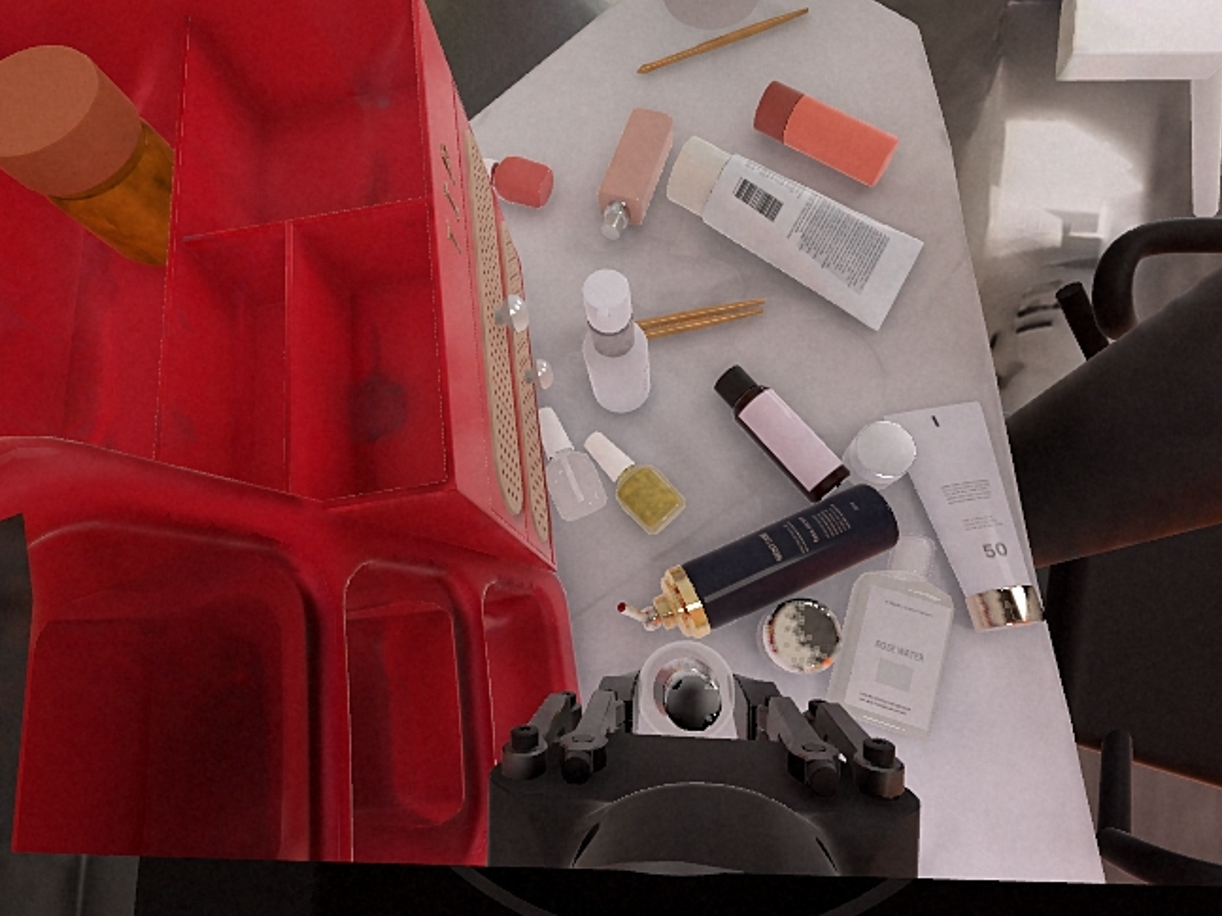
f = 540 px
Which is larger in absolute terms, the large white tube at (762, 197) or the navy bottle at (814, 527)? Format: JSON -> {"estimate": "large white tube"}
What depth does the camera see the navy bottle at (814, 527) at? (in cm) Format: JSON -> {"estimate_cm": 29.9}
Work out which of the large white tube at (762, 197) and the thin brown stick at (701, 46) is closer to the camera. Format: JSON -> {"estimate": "large white tube"}
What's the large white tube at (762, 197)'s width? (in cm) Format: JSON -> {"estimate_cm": 5.9}
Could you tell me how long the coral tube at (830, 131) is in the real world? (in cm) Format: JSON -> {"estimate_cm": 7.7}
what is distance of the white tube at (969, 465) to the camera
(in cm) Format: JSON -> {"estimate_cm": 33.1}
